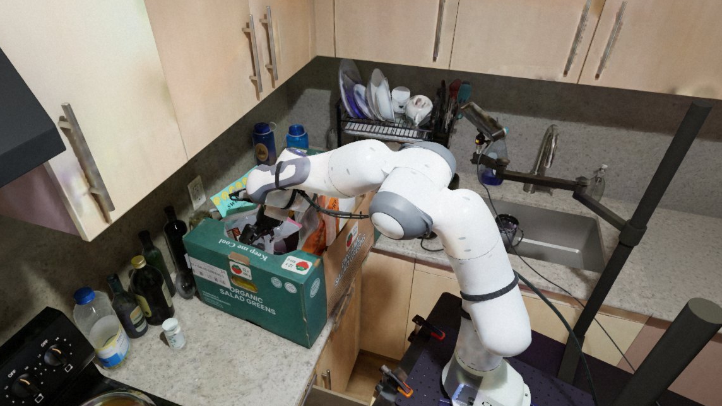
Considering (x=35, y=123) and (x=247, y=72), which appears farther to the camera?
(x=247, y=72)

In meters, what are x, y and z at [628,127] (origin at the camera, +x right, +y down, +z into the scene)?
(1.054, -0.298, 1.695)

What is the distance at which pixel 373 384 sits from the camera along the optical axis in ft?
6.84

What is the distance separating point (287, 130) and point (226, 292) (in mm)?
1109

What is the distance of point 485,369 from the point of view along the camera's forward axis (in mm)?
998

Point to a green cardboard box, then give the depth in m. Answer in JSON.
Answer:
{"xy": [303, 294], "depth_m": 1.096}

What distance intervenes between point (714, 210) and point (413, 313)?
4.306 feet

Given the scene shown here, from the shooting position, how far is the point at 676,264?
1568 millimetres

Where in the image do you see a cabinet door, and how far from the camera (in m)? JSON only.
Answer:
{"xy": [214, 52], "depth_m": 0.994}

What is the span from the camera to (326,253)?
1172mm

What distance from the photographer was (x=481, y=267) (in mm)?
795

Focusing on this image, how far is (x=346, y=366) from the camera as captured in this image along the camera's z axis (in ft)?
6.05

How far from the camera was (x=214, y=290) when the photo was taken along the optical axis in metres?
1.28

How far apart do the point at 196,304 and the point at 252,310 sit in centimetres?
24.2

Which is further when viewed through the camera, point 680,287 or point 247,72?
point 680,287

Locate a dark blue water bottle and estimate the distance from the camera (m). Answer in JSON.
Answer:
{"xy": [265, 133], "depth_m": 1.773}

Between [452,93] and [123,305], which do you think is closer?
[123,305]

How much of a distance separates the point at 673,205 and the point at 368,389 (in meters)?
1.59

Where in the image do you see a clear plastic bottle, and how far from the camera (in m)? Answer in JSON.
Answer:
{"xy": [105, 337], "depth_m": 1.099}

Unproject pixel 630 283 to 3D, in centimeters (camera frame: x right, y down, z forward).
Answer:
(93.4, 27.9, 148.9)

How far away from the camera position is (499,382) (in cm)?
102.4
